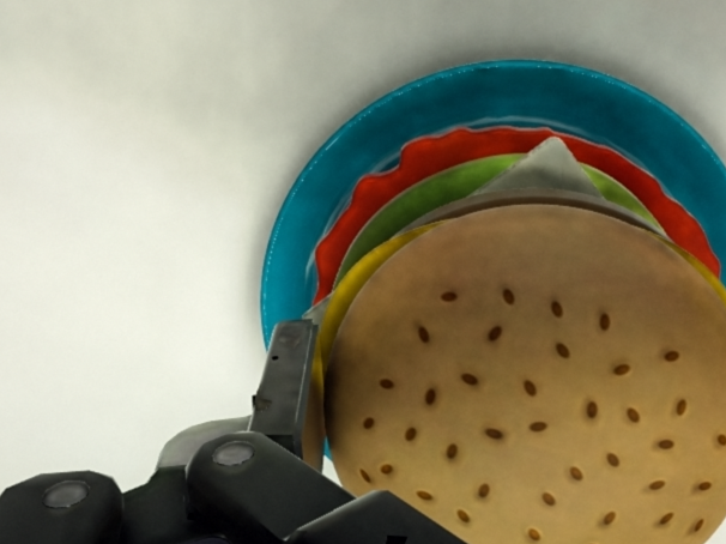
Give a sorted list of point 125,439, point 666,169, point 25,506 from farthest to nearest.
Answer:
point 125,439
point 666,169
point 25,506

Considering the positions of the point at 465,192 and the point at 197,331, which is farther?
the point at 197,331

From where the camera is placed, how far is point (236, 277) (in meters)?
0.202

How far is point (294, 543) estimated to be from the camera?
9.4 cm

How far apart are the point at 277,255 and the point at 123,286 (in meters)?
0.036

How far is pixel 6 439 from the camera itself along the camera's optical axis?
0.712 feet

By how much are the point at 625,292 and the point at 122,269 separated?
111mm

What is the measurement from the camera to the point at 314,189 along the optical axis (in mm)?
187

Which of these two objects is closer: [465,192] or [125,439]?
[465,192]

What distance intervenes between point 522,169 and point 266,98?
0.056m

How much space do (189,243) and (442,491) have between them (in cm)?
8.5

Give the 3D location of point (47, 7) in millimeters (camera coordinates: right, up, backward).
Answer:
(-61, 51, -184)

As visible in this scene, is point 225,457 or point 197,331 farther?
point 197,331

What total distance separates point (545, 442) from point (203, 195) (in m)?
0.094

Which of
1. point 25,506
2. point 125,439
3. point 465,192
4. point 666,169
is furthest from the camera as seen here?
point 125,439

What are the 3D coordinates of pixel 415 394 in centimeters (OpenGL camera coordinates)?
(0.7, -1.7, -13.8)

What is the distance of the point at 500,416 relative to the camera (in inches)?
5.28

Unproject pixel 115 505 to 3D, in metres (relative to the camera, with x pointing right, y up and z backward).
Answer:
(-0.027, -0.025, -0.108)

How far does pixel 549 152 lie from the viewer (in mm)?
160

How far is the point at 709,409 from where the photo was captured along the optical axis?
135 millimetres

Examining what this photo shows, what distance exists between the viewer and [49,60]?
0.616ft

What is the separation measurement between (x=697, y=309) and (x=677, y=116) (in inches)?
2.19

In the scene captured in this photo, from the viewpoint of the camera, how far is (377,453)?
143mm
